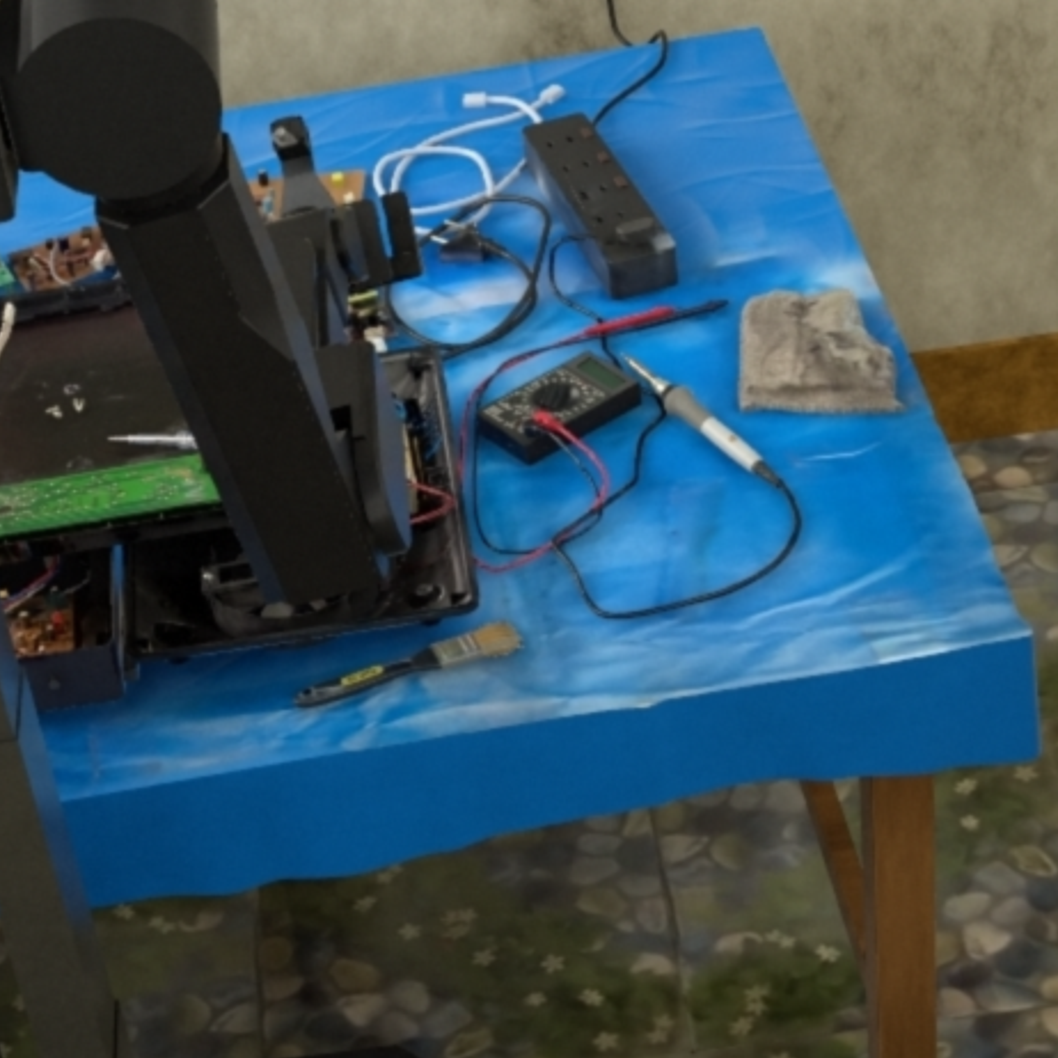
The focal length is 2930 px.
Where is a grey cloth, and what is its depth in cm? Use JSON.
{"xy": [823, 376], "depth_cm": 240.6}
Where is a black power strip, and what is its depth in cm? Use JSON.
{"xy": [642, 243], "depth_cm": 256.1}
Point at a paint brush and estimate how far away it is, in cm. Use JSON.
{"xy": [482, 644], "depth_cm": 222.2}
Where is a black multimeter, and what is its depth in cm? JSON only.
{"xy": [612, 392], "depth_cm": 242.1}
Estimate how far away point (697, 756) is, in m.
2.190
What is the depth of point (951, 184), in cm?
325.4
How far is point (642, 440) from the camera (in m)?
2.399
